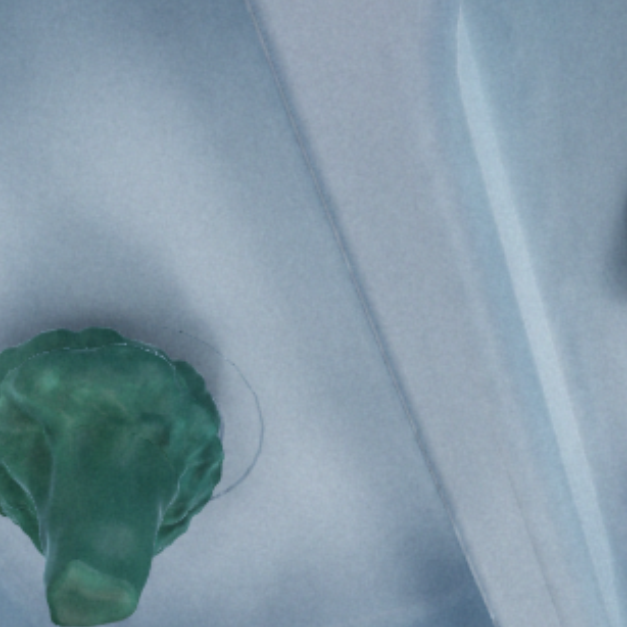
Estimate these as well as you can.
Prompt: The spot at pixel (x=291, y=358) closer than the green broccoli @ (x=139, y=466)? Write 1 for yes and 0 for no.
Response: 0

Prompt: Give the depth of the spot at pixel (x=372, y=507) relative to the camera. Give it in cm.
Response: 20.1 cm

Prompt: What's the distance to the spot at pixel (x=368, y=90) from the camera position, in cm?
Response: 9.5 cm

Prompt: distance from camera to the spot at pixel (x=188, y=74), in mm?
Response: 146 mm

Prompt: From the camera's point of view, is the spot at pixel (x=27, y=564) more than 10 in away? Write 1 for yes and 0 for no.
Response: 0

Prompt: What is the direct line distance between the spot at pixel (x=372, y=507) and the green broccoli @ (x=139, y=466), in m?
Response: 0.068 m

